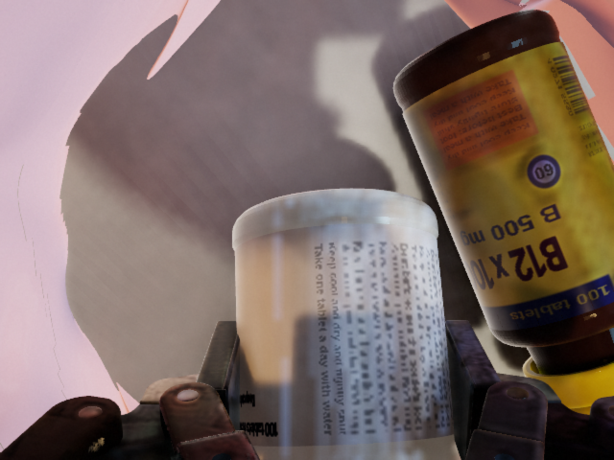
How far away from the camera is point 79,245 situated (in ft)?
0.71

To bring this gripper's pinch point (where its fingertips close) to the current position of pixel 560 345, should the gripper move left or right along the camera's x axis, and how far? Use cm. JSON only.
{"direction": "right", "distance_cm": 5.9}

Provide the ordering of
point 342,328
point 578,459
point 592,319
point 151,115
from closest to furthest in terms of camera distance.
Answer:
point 578,459 → point 342,328 → point 592,319 → point 151,115

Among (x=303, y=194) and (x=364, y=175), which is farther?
(x=364, y=175)

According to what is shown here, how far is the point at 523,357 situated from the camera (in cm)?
22.0

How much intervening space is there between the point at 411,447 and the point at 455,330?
3.6cm

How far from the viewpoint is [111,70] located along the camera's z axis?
217 mm

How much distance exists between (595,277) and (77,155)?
0.16 m

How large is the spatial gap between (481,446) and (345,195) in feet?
0.22

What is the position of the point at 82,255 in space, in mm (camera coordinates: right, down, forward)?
(-72, 8, 215)

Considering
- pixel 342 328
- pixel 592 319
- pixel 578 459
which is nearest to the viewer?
pixel 578 459

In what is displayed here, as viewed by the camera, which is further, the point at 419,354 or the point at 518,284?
the point at 518,284

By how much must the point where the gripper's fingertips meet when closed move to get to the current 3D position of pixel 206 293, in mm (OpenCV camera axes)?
(-41, -12, 32)

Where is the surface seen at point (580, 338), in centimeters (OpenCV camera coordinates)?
(7.2, 2.9, 17.8)

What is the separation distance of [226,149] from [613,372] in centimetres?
13.0

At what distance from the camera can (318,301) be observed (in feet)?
0.50

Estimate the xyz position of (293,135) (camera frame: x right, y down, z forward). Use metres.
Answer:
(-0.005, -0.031, 0.219)

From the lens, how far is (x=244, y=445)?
11.1 cm

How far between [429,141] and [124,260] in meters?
0.10

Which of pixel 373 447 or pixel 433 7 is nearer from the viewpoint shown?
pixel 373 447

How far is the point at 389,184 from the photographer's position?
22.0 centimetres

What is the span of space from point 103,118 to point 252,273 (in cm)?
8.8

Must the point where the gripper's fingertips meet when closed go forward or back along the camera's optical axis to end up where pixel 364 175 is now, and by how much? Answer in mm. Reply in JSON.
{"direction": "forward", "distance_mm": 35}

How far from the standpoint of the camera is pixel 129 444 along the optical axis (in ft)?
0.42

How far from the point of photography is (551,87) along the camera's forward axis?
17.3 cm

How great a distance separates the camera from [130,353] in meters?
0.21

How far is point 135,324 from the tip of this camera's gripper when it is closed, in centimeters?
7.1
